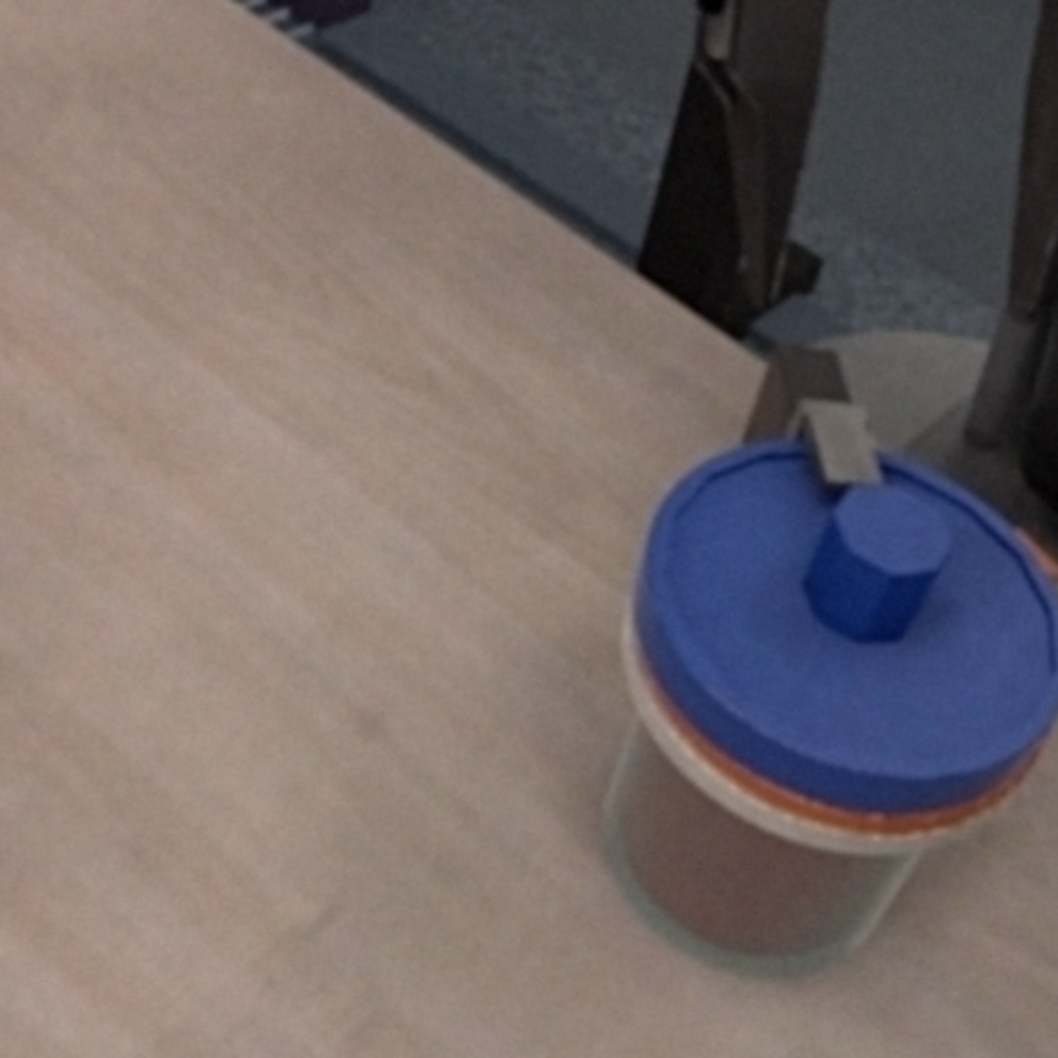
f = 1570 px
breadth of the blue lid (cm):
6.8
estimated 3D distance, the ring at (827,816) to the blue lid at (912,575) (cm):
3.7
